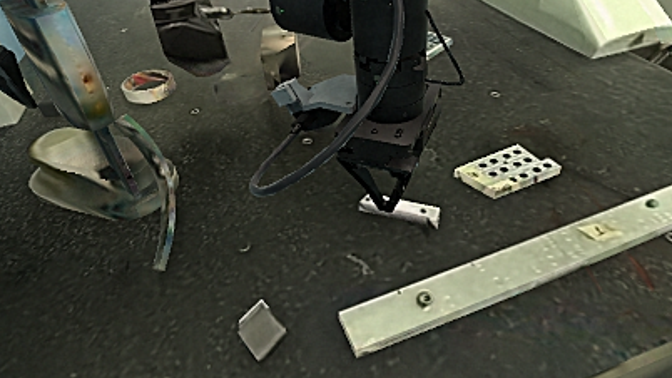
nearest to cam (the long white bar @ 609,224|the spot at 560,0):
the long white bar @ 609,224
nearest to cam (the spot at 371,54|the spot at 92,116):
the spot at 371,54
nearest to cam (the spot at 221,14|the spot at 261,360):
the spot at 261,360
the spot at 649,208 depth:
42.1 centimeters
3D dist the spot at 649,208 to the long white bar @ 609,224:
5.2 centimeters
depth to the spot at 505,283:
37.5 centimeters
spatial distance the spot at 221,14 to the spot at 560,0:
59.1 centimeters
